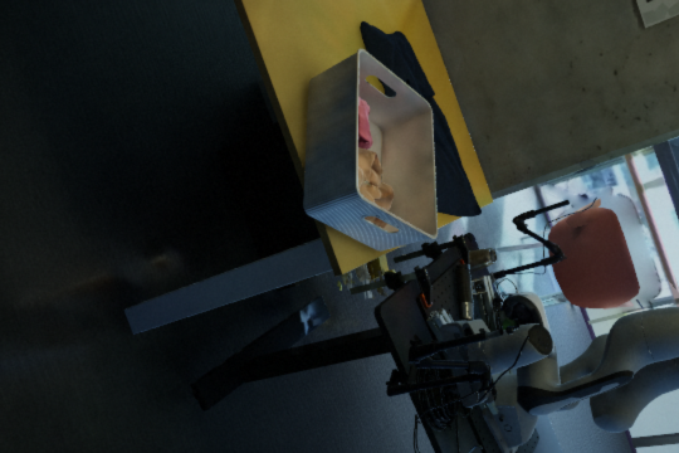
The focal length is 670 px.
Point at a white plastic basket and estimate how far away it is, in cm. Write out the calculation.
Location: (411, 142)
Edges: (370, 54), (370, 246)
Size in the image = 246 - 54 = 192 px
Actual size ≈ 44.1 cm
Distance = focal length · actual size / size in the image = 670 · 44.1 / 192 = 153.9 cm
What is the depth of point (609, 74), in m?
1.992
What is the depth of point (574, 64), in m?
2.034
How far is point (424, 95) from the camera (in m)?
2.004
